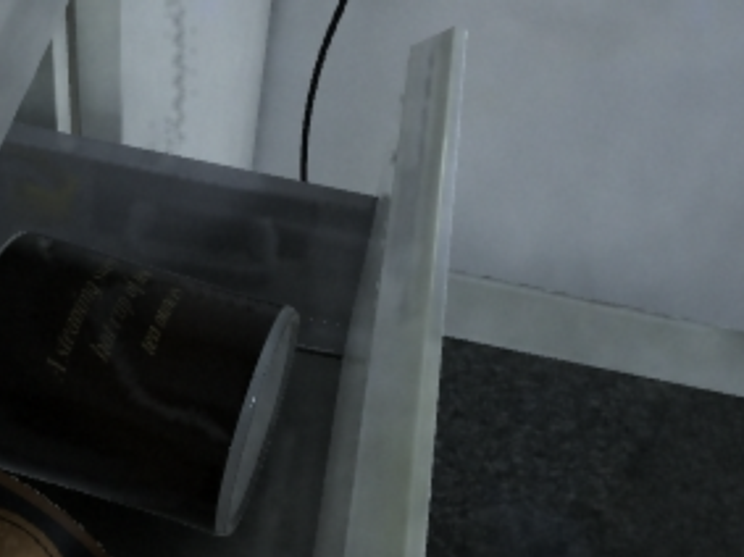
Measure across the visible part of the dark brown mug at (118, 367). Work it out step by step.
Physical size ≈ 8.3 cm
Edge pixels: (82, 490), (149, 265)
Size in pixels = √((149 − 82)² + (490 − 265)²) = 235 px
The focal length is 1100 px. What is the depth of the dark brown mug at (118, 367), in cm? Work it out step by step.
Distance from the camera = focal length × physical size / size in pixels = 1100 × 8.3 / 235 = 38.9 cm
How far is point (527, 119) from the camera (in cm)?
117.1
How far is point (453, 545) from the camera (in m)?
1.27
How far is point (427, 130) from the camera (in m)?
0.38
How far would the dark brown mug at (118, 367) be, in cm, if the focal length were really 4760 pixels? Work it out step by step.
Distance from the camera = focal length × physical size / size in pixels = 4760 × 8.3 / 235 = 168.1 cm
